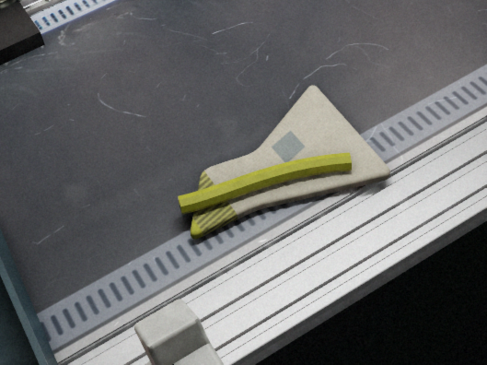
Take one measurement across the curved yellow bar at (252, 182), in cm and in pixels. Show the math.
Actual size ≈ 16.9 cm
Opposite edges: (178, 203), (350, 157)
Apparent size = √((350 − 178)² + (203 − 157)²) = 178 px
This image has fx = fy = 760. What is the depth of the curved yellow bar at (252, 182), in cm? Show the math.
Depth = focal length × actual size ÷ apparent size = 760 × 16.9 ÷ 178 = 72.2 cm
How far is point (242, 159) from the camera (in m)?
0.749
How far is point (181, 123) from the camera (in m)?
0.803
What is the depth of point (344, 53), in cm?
84.1
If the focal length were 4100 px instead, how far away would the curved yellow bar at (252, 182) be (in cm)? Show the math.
Depth = focal length × actual size ÷ apparent size = 4100 × 16.9 ÷ 178 = 389.3 cm
